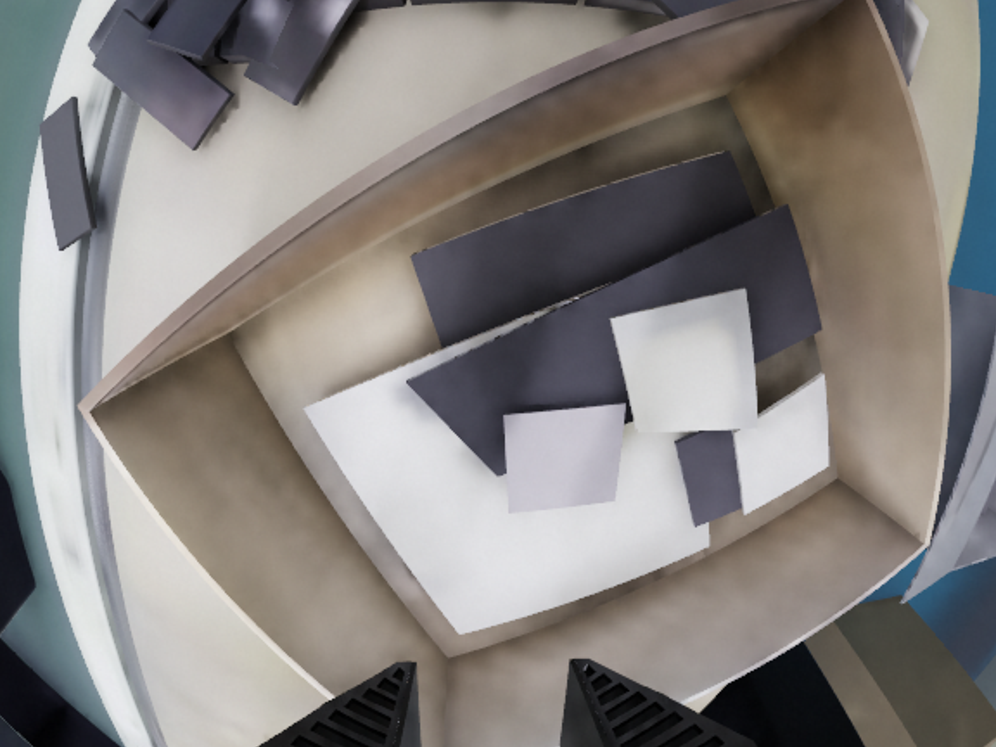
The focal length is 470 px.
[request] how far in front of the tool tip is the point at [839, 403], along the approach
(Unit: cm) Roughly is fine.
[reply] 5 cm
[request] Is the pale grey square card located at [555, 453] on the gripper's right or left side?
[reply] right
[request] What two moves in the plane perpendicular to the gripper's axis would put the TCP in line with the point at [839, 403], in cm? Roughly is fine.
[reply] right by 14 cm, up by 7 cm
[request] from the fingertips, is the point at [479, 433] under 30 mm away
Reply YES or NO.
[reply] NO
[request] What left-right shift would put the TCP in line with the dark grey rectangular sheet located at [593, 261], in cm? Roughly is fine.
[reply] right by 3 cm
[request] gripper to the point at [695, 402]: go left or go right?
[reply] right
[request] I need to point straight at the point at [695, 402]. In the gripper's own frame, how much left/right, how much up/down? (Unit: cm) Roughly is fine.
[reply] right by 7 cm, up by 7 cm
